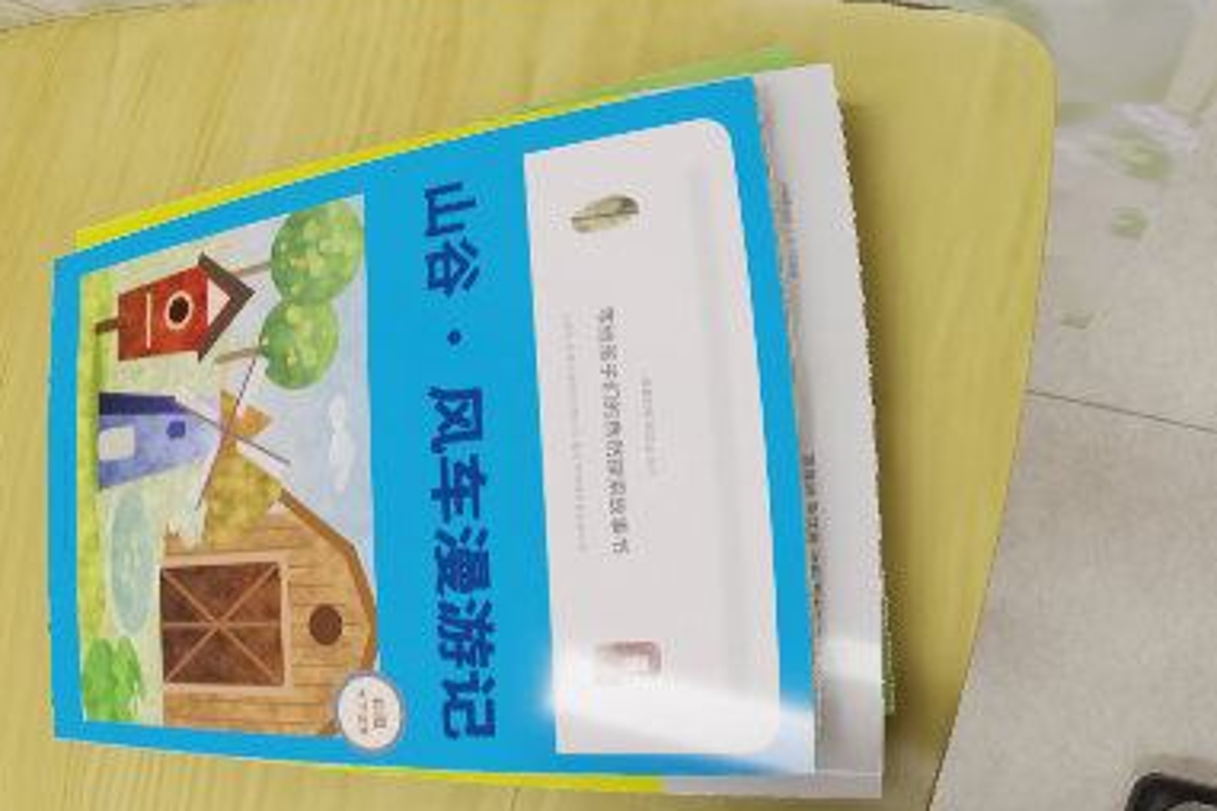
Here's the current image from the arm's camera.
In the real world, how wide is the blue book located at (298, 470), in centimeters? 15.2
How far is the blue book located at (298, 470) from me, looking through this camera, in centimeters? 24.7
